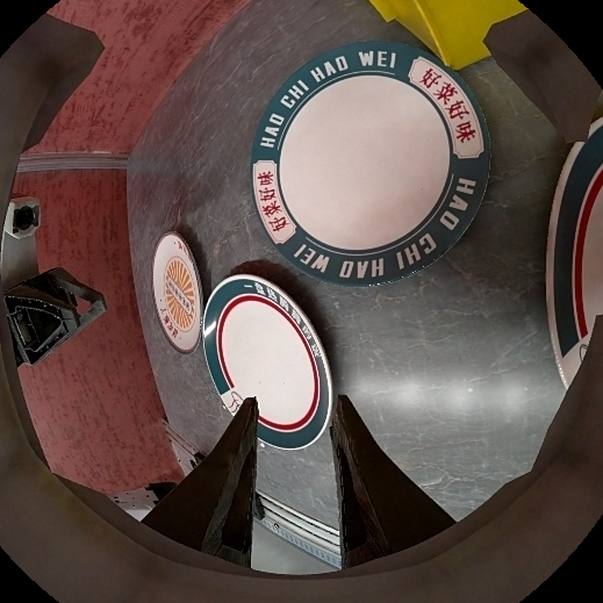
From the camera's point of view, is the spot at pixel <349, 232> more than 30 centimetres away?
no
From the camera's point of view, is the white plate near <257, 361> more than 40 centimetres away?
no
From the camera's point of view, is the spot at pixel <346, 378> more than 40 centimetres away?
no
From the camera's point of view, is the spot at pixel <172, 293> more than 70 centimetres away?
no
